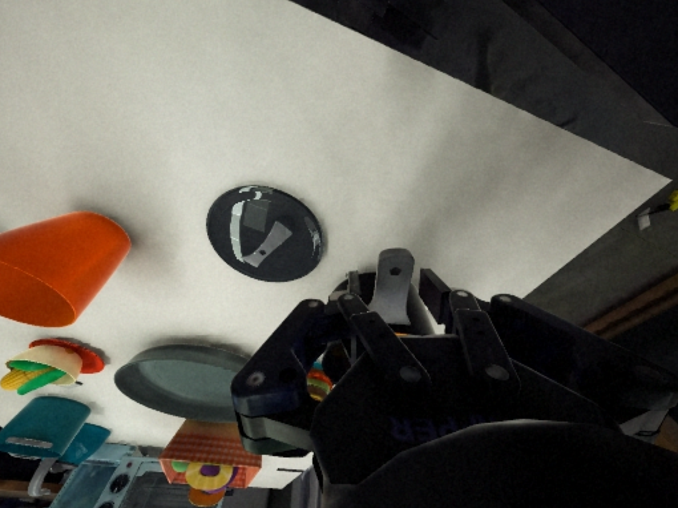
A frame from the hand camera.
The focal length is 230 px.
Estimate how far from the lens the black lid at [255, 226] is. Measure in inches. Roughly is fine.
8 inches
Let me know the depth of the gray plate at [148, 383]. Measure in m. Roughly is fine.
0.41 metres
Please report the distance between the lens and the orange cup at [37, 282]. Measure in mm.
199 millimetres
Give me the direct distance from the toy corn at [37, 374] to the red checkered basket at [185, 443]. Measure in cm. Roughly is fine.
25 centimetres
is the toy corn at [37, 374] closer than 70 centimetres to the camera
Yes
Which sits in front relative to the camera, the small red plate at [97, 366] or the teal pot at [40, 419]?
The small red plate
